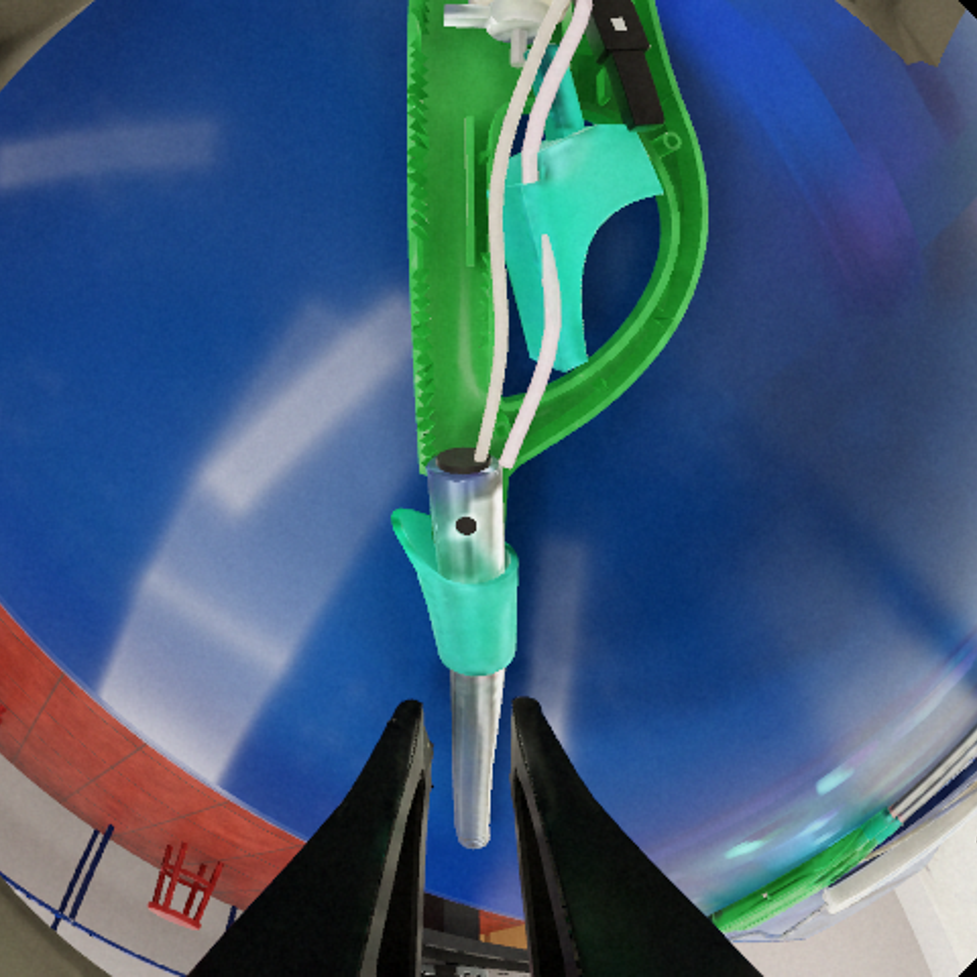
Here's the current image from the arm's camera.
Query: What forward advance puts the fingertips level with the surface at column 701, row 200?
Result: 0.5 centimeters
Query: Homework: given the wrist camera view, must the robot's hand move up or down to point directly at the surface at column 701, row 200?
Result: up
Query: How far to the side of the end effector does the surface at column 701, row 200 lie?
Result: right 3.4 centimeters
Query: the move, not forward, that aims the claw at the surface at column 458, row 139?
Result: left 0.1 centimeters, then up 10.5 centimeters
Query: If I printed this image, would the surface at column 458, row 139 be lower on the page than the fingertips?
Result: no
